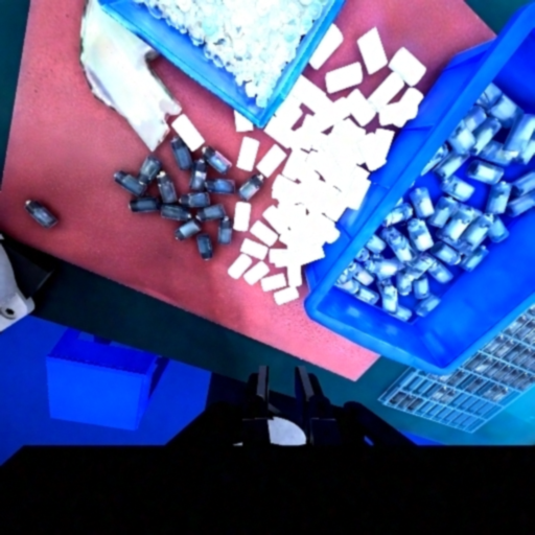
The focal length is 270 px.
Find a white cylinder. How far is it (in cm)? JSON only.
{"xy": [363, 106], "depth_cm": 21.1}
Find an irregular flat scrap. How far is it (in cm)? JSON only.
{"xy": [165, 107], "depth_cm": 21.6}
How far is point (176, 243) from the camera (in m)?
0.272
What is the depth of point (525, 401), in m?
0.407
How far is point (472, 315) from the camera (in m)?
0.265
